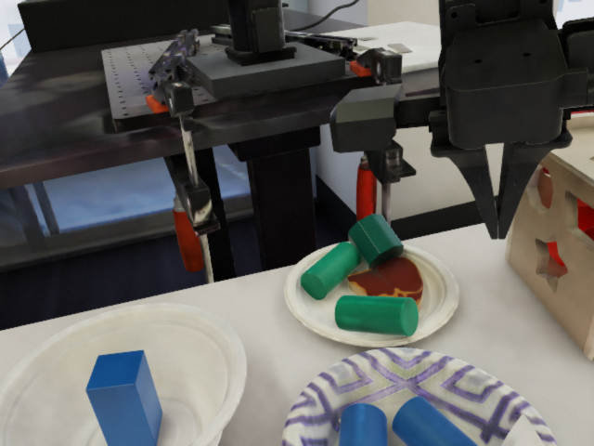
- Kindly provide the distance between the green cylinder seen at (339, 258) and point (353, 289). Give it in meters. Number only.
= 0.031
- What's the as-the-crow-flies distance from point (111, 1) to point (193, 64)? Give it in meters. Number only.
= 0.558
- Need depth of the blue block seen at (126, 398) from the camera. Give it in meters. Number only.
= 0.298
- Depth of the green cylinder seen at (339, 258) from the viewer? Give it in meters. Number only.
= 0.455
- What depth does the camera see point (529, 229) at? Give it in meters. Number only.
= 0.430
- The faceted green block seen at (379, 248) is less than 0.8 m from camera, true? Answer yes or no.
= Yes
- Is point (353, 289) at a shallower depth than point (277, 252)? Answer yes or no.
= Yes
- Is point (111, 1) nearer the camera than point (190, 392) is? Answer yes or no.
= No
